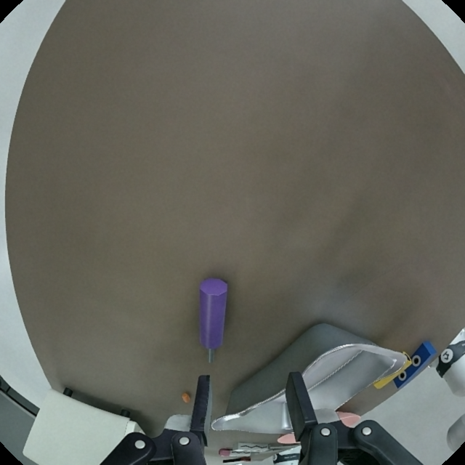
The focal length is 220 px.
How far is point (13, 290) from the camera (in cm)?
18.2
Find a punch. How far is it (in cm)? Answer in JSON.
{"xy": [211, 332], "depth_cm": 16.1}
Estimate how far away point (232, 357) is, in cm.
20.7
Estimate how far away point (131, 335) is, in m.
0.196
